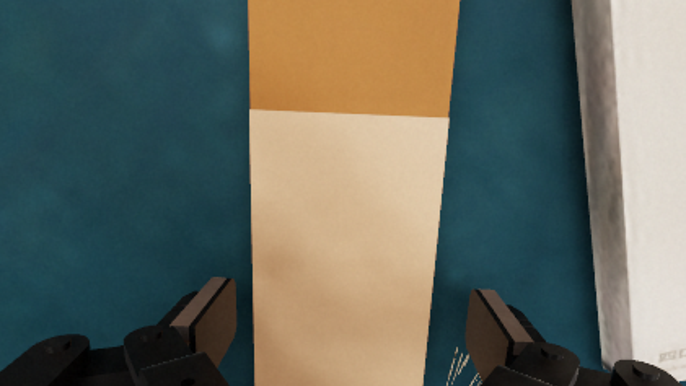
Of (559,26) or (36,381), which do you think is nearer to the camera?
(36,381)

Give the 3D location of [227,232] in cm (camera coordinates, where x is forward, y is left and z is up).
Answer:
(16.1, 4.3, -1.5)

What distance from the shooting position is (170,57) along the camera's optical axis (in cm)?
15.0

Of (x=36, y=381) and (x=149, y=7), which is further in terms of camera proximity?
(x=149, y=7)

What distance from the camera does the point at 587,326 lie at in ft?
0.545

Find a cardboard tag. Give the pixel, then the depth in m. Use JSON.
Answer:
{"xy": [338, 61], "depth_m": 0.147}

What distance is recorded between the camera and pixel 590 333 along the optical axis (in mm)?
167

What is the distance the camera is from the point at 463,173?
0.156 meters

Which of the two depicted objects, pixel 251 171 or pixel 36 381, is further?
pixel 251 171

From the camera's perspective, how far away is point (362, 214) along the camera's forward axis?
0.513 ft

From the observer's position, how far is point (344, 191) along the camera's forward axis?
15.5 centimetres

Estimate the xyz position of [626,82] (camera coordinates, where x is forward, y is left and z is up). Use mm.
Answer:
(128, -83, 32)

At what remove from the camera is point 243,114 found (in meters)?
0.153

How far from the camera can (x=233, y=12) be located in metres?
0.147

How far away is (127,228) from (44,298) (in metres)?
0.045

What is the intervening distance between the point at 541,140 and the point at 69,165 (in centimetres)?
16.7

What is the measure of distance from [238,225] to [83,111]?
2.54 inches

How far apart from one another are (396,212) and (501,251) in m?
0.043
